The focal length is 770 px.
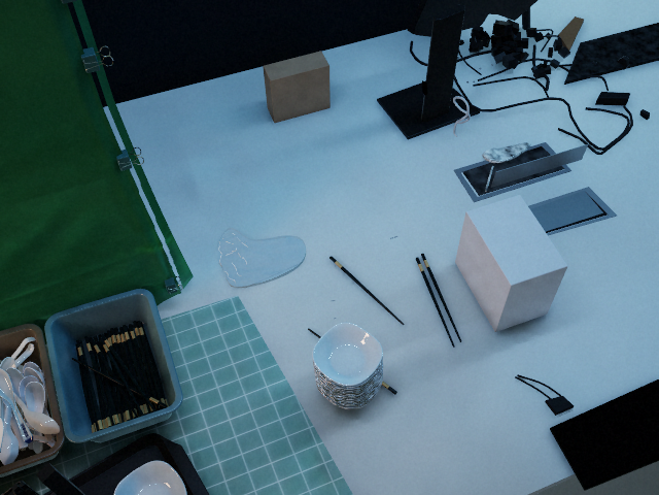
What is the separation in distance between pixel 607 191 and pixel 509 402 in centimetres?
64.3

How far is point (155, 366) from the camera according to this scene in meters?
1.62

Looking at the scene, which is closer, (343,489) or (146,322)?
(343,489)

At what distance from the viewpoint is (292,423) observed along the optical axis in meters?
1.56

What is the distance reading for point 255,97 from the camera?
6.907 ft

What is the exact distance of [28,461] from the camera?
1.42 m

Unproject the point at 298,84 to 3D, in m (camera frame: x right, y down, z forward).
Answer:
(-0.080, -0.418, 1.967)

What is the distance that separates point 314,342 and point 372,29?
1047 millimetres

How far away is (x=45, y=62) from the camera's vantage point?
1.14 meters

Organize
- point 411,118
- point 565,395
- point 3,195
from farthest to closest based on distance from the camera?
point 411,118 → point 565,395 → point 3,195

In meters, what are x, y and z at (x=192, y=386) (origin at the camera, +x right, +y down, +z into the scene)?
(-0.288, 0.290, 1.607)

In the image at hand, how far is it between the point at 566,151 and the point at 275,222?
2.437ft

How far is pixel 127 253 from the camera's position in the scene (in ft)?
5.09

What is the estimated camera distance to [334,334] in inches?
60.53

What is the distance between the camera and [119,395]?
1578 millimetres

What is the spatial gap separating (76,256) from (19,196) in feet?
0.68

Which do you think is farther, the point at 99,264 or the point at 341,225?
the point at 341,225
